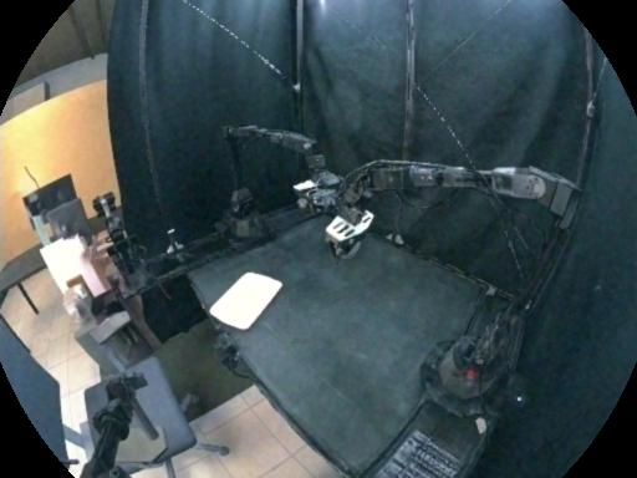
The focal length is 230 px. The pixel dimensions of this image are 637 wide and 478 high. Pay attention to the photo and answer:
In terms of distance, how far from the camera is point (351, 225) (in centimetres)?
50.5

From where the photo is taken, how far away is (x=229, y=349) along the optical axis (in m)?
0.490

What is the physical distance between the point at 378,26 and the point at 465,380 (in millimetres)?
1123

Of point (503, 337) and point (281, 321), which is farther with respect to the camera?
point (281, 321)

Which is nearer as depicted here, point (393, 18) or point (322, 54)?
point (393, 18)

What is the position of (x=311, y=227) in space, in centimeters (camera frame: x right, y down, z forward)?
(-3.2, -5.5, 109.8)

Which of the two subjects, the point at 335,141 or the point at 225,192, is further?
the point at 225,192

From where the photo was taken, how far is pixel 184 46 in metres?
0.608

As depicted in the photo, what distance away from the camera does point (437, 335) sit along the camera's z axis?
0.553m

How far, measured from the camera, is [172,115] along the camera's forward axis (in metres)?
0.733

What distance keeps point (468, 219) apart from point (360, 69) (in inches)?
28.18

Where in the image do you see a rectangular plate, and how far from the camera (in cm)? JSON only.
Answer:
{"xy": [245, 296], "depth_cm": 69.6}

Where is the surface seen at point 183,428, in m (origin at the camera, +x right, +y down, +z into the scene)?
(-0.469, 0.659, 0.529)

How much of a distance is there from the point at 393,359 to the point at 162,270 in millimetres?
1015

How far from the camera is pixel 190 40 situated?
0.609 m

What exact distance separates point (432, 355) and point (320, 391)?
26.9cm

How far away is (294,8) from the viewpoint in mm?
779

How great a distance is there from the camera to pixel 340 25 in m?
0.722
